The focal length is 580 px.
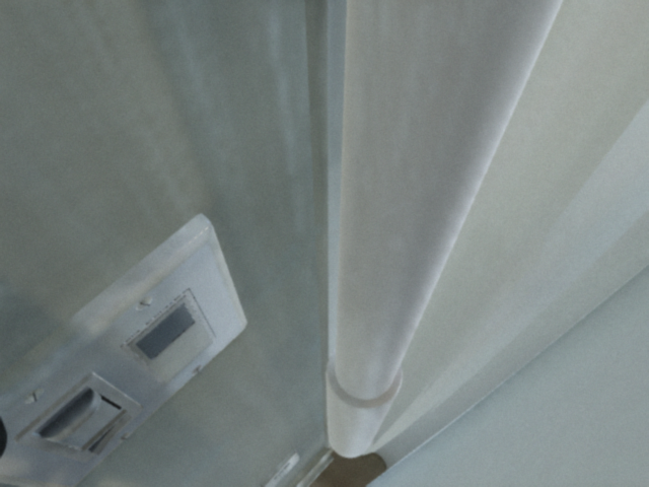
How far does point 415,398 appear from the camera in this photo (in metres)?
0.577

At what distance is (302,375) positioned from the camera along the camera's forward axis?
1.808 ft

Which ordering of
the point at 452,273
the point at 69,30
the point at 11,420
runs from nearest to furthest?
the point at 69,30
the point at 11,420
the point at 452,273

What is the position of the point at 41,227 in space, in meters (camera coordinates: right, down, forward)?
(-0.076, -0.004, 0.154)

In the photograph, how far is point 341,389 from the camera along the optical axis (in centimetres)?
10.5

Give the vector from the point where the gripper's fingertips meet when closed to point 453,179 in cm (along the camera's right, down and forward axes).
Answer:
(1.1, -1.6, -5.0)

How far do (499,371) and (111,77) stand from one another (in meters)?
0.385

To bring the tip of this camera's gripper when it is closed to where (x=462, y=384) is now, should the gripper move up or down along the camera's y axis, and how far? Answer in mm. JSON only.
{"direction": "down", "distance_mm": 113}

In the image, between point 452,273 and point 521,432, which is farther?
point 452,273

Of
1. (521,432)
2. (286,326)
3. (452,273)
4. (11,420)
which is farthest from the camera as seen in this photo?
(286,326)

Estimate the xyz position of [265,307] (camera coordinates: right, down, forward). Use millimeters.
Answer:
(-35, 38, 336)

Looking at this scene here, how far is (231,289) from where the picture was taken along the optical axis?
0.848 feet

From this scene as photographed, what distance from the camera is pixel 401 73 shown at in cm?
2.9

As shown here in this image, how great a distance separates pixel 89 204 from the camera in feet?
0.534

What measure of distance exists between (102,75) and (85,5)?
0.061 ft

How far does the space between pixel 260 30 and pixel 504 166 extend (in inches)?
3.84

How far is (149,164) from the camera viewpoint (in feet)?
0.561

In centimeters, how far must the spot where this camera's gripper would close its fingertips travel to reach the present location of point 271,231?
18.6

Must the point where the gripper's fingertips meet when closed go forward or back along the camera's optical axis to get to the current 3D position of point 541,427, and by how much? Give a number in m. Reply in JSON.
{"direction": "back", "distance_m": 0.053}

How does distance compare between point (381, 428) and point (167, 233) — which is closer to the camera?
point (167, 233)

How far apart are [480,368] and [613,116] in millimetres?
322

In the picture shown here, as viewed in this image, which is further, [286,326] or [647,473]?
[286,326]

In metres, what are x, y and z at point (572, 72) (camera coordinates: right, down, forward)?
(0.068, -0.047, 0.158)

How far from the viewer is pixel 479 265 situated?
10.79 inches

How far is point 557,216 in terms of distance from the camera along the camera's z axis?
0.217 metres

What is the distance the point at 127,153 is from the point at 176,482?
1.204ft

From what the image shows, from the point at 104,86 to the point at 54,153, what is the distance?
0.068 feet
